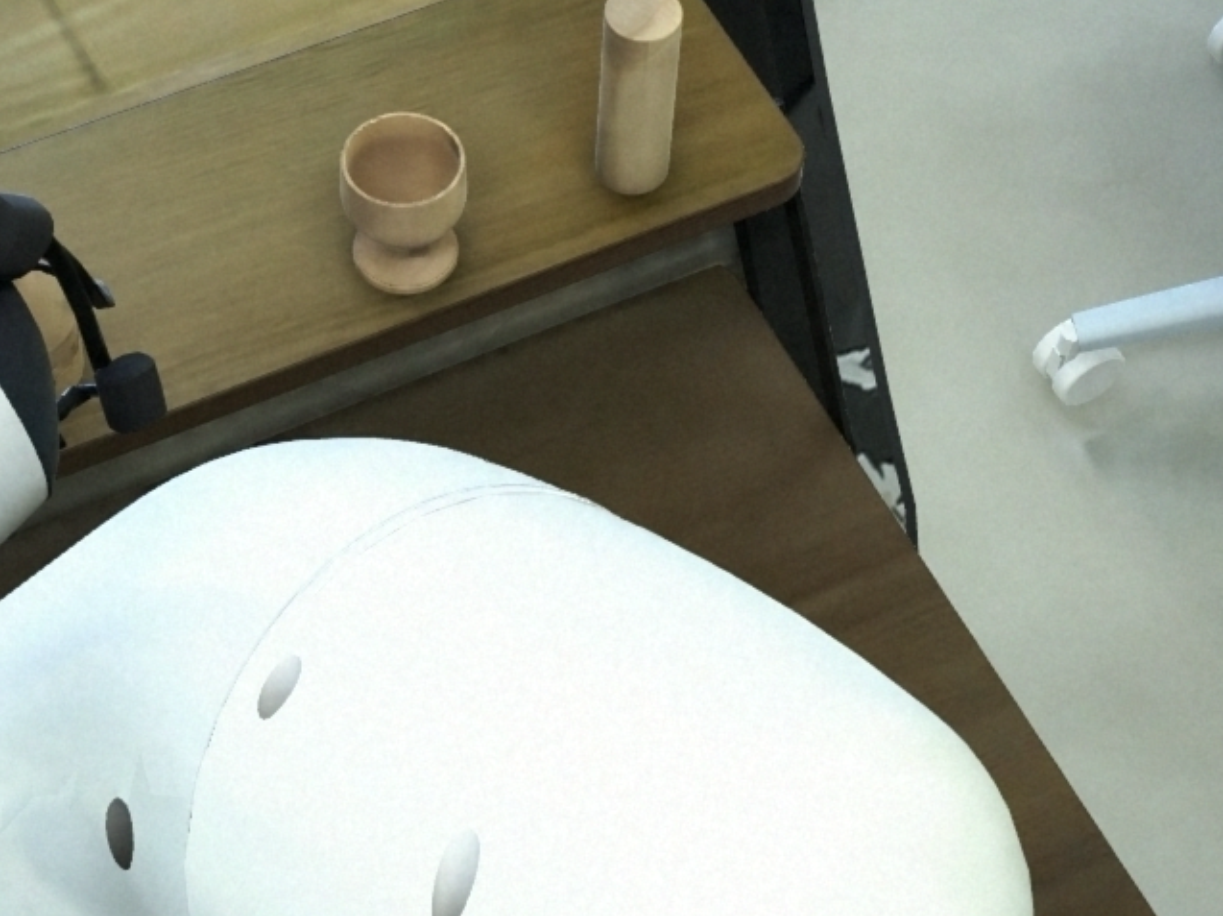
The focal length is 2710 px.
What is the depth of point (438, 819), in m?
0.394
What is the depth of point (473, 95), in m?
1.106
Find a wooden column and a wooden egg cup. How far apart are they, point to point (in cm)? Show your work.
Wooden column: pixel (644, 48), depth ≈ 100.7 cm
Wooden egg cup: pixel (427, 191), depth ≈ 104.2 cm
Difference across the image ≈ 9.6 cm
Depth difference = 104.2 - 100.7 = 3.5 cm
Distance = √(difference across the image² + depth difference²) = √(9.6² + 3.5²) = 10.2 cm
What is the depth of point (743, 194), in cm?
108.0
